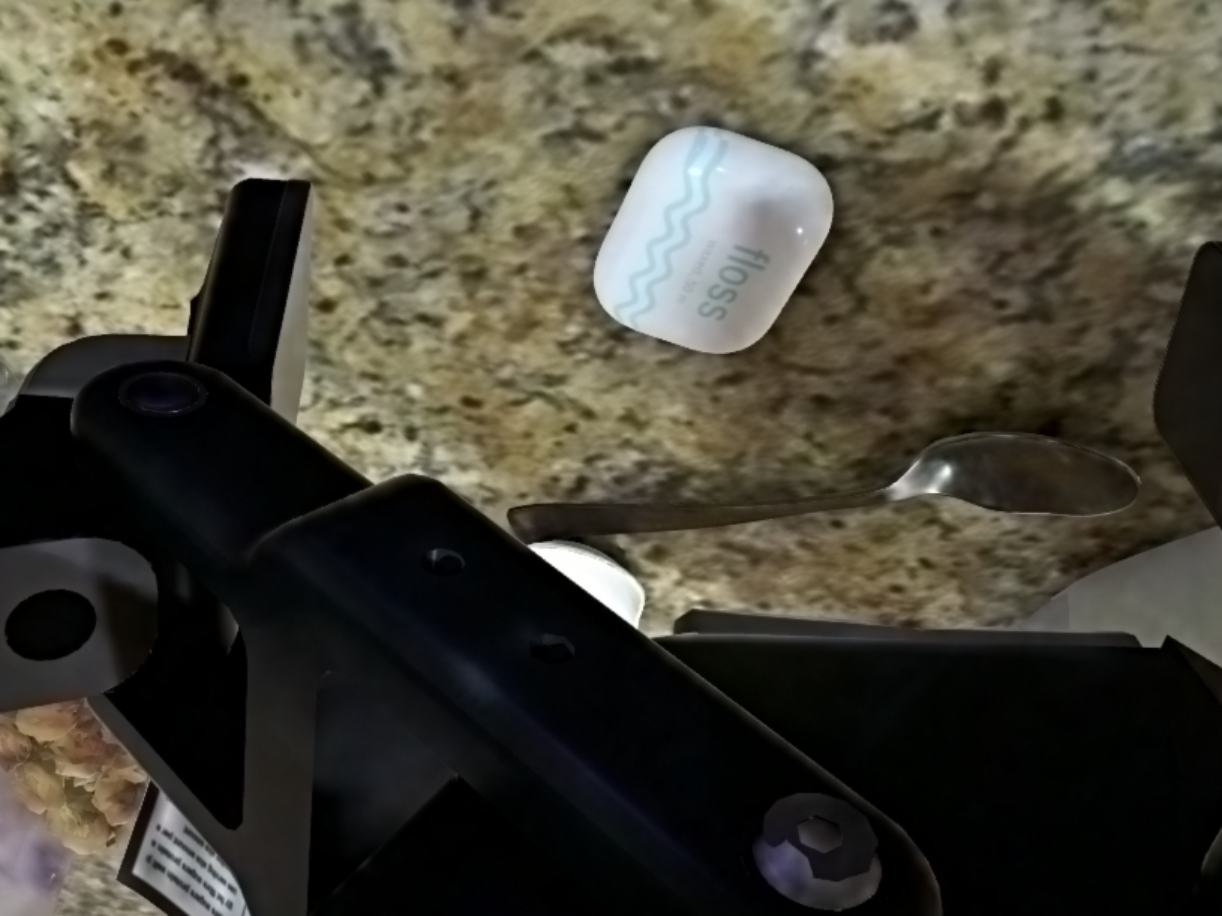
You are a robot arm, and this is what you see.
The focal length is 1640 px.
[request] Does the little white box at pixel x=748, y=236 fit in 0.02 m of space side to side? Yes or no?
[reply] No.
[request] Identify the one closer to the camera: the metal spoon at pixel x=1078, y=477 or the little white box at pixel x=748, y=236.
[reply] That would be the little white box.
